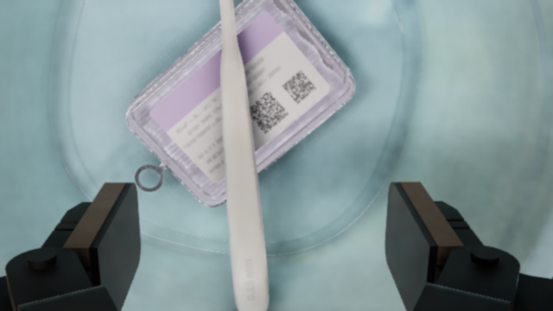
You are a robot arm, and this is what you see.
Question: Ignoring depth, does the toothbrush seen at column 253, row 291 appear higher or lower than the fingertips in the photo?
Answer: Lower

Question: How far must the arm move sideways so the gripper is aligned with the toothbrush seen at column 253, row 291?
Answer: Left 0.4 centimeters

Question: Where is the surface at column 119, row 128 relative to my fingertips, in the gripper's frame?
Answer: Left 6.5 centimeters, then down 1.6 centimeters, then forward 13.6 centimeters

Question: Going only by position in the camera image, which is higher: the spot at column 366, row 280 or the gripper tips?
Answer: The gripper tips

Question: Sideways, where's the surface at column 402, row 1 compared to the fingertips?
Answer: Right 6.2 centimeters

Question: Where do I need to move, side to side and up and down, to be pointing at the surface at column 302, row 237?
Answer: Right 2.0 centimeters, then down 7.2 centimeters

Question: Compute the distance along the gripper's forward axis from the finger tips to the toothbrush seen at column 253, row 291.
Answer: ~9.6 centimeters

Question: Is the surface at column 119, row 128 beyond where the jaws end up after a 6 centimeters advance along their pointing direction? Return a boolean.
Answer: True

